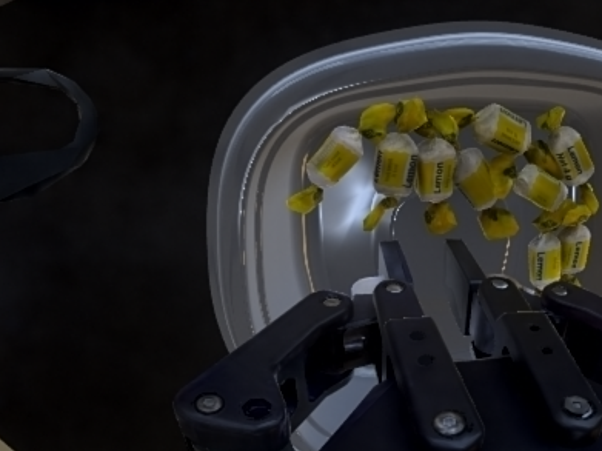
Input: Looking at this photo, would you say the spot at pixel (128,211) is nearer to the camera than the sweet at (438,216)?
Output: nope
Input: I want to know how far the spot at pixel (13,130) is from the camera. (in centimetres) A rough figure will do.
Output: Looks like 18 cm.
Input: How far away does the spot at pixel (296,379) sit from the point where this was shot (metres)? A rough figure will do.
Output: About 0.10 m.
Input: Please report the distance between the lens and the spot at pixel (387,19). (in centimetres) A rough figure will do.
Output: The camera is 15 cm from the spot at pixel (387,19).
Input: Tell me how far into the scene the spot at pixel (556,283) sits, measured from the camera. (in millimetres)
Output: Estimated at 114 mm.
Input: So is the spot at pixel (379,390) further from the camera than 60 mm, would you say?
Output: yep
